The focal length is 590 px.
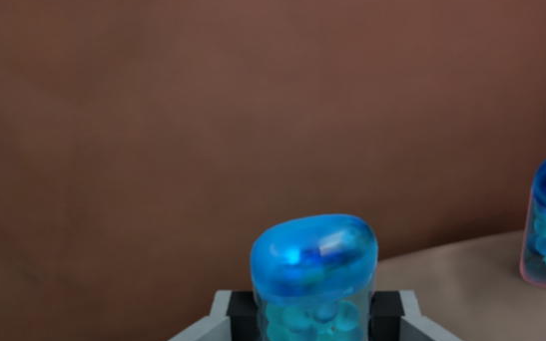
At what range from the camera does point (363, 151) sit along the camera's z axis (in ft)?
0.79

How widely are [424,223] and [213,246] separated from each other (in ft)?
0.32

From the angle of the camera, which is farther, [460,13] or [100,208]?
[100,208]

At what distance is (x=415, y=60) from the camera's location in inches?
8.46

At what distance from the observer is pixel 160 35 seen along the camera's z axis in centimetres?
20.0

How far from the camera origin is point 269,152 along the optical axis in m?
0.23

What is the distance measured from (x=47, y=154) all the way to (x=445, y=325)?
17.1 cm

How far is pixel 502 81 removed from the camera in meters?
0.23

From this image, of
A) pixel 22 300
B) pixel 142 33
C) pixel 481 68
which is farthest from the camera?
pixel 22 300

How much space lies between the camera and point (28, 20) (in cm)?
19.3

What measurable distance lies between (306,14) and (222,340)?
11.0 cm

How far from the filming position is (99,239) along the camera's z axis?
0.838 feet

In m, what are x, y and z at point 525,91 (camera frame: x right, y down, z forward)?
(0.100, -0.032, 0.229)

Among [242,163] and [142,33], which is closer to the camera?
[142,33]

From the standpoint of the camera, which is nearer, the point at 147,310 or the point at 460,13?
the point at 460,13

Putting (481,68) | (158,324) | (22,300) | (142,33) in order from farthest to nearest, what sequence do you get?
(158,324) → (22,300) → (481,68) → (142,33)

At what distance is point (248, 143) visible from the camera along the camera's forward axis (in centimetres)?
23.1

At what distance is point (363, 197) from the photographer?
10.08 inches

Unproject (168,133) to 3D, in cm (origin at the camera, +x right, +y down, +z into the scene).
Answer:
(-3.9, -1.4, 22.5)

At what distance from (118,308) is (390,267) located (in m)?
0.13

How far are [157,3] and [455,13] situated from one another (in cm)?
10.2

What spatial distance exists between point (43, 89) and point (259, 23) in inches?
3.05

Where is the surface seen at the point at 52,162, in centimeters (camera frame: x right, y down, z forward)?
(-8.3, -0.3, 22.9)
